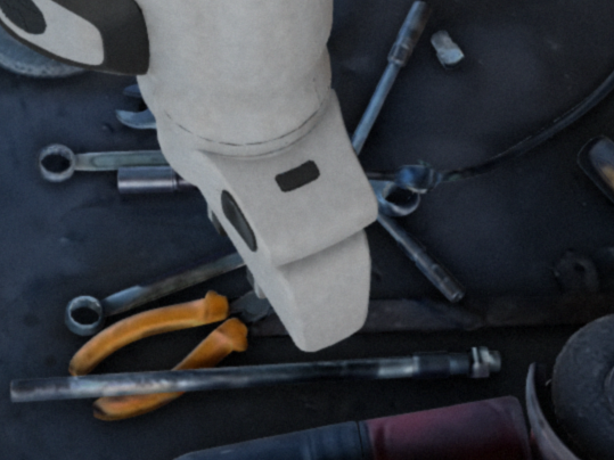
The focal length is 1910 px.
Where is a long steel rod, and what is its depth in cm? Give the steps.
Pixel: (104, 386)
Edge pixels: (10, 386), (501, 361)
Apparent size = sqrt((501 - 10)**2 + (386 - 361)**2) = 492 px
Real size ~ 27.9 cm
Distance from the camera = focal length * real size / apparent size = 1910 * 27.9 / 492 = 108.3 cm
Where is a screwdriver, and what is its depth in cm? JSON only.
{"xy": [596, 155], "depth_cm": 117.4}
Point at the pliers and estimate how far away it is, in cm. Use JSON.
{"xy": [171, 317], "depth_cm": 111.6}
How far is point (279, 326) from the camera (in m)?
1.13
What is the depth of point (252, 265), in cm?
99.9
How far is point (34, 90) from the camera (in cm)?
122.7
